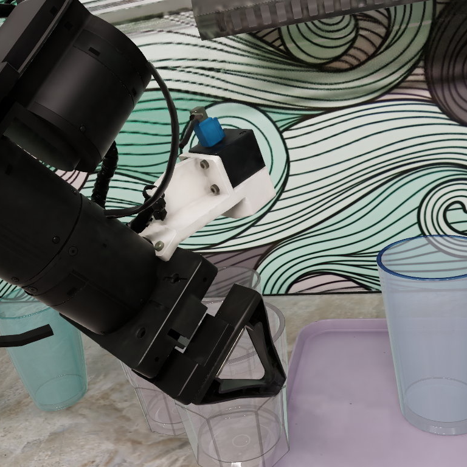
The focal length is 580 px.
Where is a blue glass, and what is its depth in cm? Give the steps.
Pixel: (423, 328)
Edge pixels: (425, 431), (438, 234)
Apparent size = sqrt((438 - 425)^2 + (431 - 234)^2) = 197 px
True size: about 15.6 cm
Depth = focal length * true size / apparent size = 580 * 15.6 / 197 = 45.9 cm
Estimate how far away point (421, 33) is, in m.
0.63
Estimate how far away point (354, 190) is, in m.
0.71
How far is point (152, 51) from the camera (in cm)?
72.1
